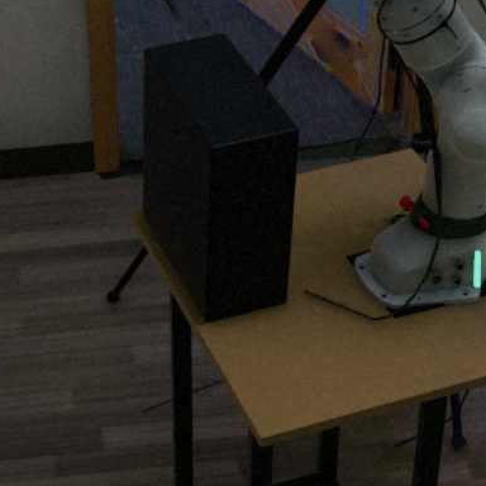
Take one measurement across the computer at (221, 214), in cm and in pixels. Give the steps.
True span ≈ 46.7 cm
Endpoints: (221, 33), (221, 319)
Span in pixels = 319 − 33 = 286 px
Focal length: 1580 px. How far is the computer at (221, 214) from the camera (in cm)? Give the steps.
Depth = focal length × true span ÷ span in pixels = 1580 × 46.7 ÷ 286 = 258.0 cm
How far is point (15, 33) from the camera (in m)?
4.017
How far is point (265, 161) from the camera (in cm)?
237.3
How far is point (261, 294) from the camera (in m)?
2.528
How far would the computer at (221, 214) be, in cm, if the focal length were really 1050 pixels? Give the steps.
Depth = focal length × true span ÷ span in pixels = 1050 × 46.7 ÷ 286 = 171.5 cm
